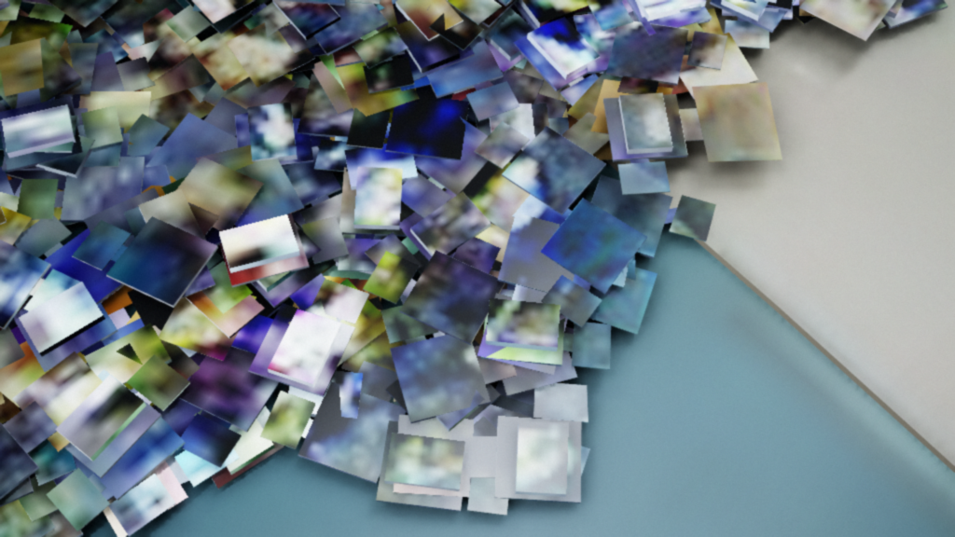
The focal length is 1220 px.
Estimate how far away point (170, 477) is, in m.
0.17
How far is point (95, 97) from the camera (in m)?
0.20
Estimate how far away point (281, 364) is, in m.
0.18
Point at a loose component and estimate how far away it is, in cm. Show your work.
Position in the image: (636, 133)
Edges: (610, 148), (774, 123)
Size in the image = √((774 − 610)² + (148 − 123)²) = 166 px
Real size ≈ 2.7 cm
Distance = focal length × real size / size in the image = 1220 × 2.7 / 166 = 19.8 cm
